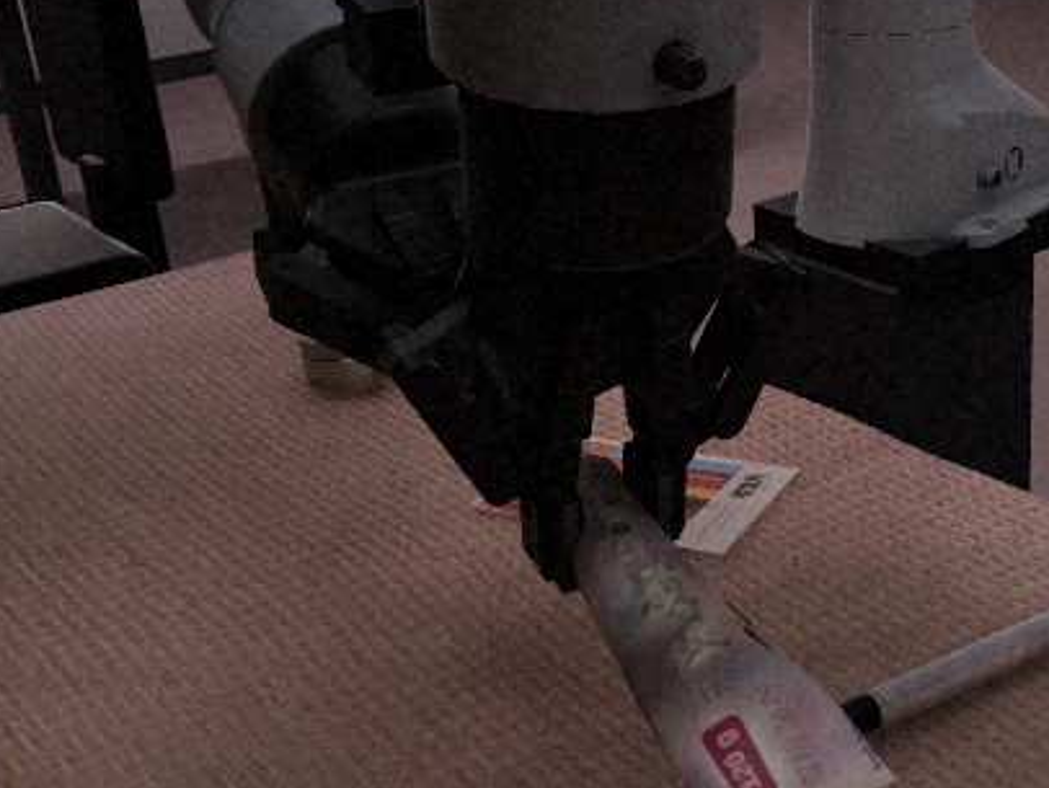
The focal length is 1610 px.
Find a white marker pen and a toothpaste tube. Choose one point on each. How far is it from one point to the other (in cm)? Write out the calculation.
White marker pen: pixel (1008, 647), depth ≈ 64.8 cm
Toothpaste tube: pixel (781, 732), depth ≈ 44.3 cm
Gap in the image plane ≈ 9.4 cm
Depth gap = 64.8 − 44.3 = 20.5 cm
Total distance = √(gap in the image plane² + depth gap²) = √(9.4² + 20.5²) = 22.6 cm
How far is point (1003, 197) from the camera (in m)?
1.122
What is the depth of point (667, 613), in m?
0.466
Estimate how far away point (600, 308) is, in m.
0.456
